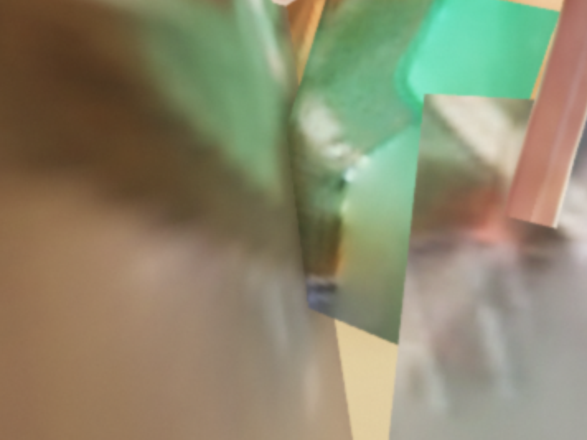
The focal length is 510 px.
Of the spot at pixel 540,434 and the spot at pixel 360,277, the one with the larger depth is the spot at pixel 360,277.
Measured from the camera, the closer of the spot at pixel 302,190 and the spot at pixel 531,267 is the spot at pixel 531,267.
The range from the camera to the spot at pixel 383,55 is 8.6in.
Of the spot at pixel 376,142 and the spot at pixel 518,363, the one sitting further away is the spot at pixel 376,142.
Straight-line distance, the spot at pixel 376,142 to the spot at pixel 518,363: 4.2in.
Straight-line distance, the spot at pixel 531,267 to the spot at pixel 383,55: 4.5in.
